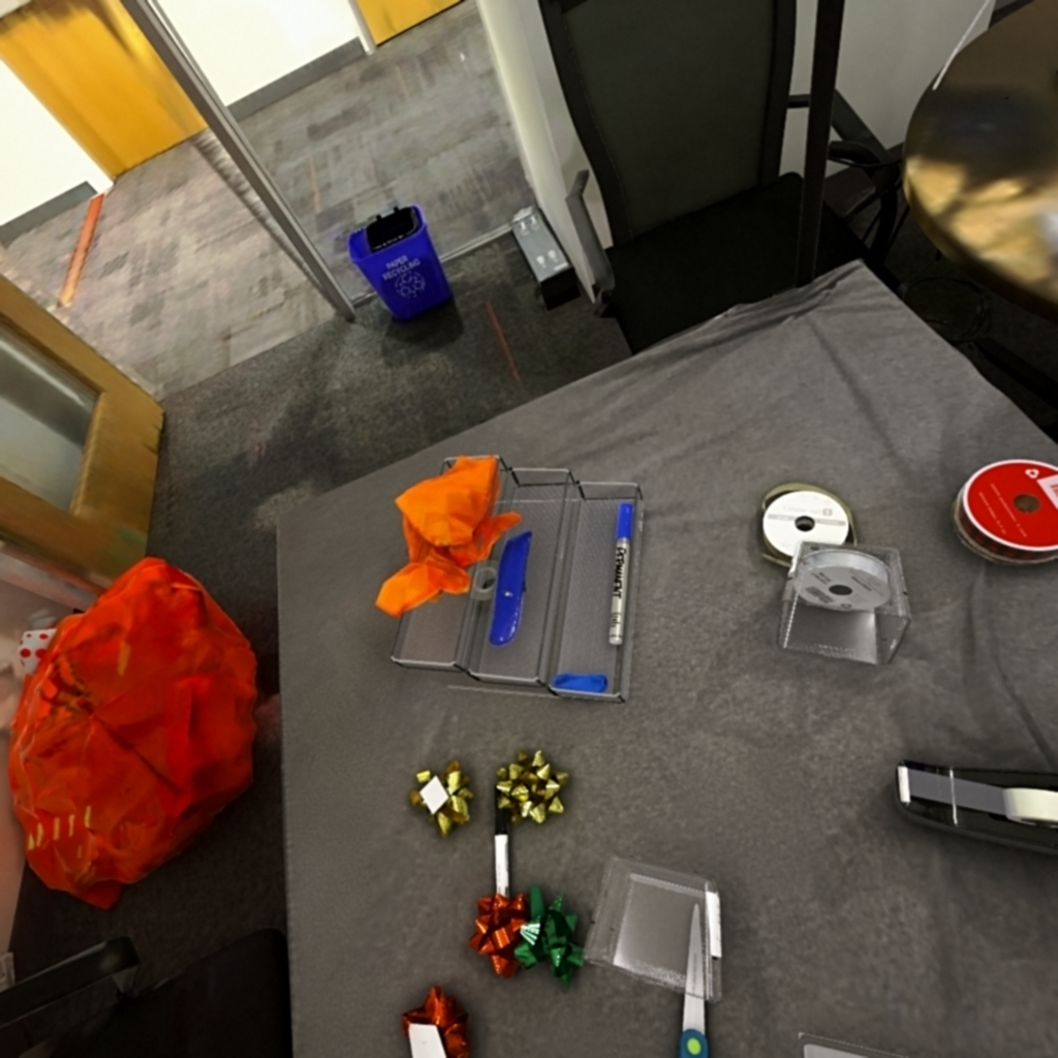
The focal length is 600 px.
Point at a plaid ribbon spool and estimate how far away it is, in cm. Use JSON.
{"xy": [992, 499], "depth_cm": 56.2}
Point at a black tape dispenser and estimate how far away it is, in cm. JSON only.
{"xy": [946, 799], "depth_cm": 45.3}
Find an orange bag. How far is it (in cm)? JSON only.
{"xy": [160, 758], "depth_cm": 122.7}
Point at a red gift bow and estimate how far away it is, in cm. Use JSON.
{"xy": [500, 944], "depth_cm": 51.9}
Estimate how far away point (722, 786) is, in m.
0.555
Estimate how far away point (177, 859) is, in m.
1.472
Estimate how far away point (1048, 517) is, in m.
0.540
